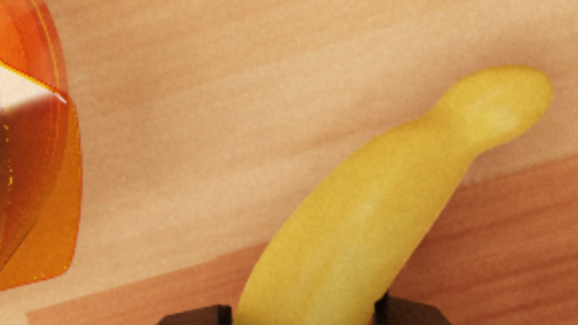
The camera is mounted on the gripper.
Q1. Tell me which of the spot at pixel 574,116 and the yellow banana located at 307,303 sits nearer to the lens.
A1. The yellow banana located at 307,303 is closer.

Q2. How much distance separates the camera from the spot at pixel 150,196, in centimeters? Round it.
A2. Around 20cm.

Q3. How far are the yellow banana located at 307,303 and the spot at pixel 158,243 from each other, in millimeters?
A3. 54mm

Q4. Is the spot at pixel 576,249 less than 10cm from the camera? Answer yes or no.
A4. No.

